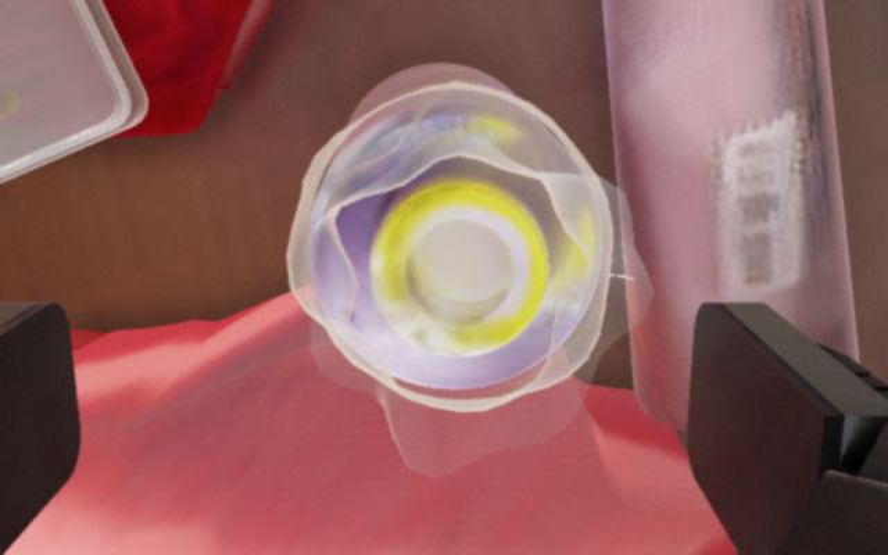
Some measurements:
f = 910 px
Nearer to the end effector: point (774, 147) or the purple cylinder seen at (514, 293)?
(1) the purple cylinder seen at (514, 293)
(2) point (774, 147)
Answer: (1)
What's the image-vertical offset of point (164, 56) from the gripper's line in the wrist camera?
(1) down 4 cm
(2) up 4 cm
Answer: (2)
Gripper frame: point (161, 404)'s up/down offset from the tool axis?
(1) down 3 cm
(2) up 3 cm
Answer: (1)
By how much, and which way, is point (164, 56) off to the side of the gripper?
(1) left 6 cm
(2) right 6 cm
Answer: (1)
how far ahead along the gripper direction is point (164, 56)
(1) 25 cm
(2) 12 cm
(3) 3 cm
(4) 6 cm
Answer: (2)
sideways offset point (161, 404) vs gripper
(1) left 5 cm
(2) right 5 cm
Answer: (1)
Along the gripper's pointing direction, how far is the fingertip plane from point (161, 404)?
(1) 5 cm
(2) 8 cm
(3) 2 cm
(4) 3 cm
Answer: (2)
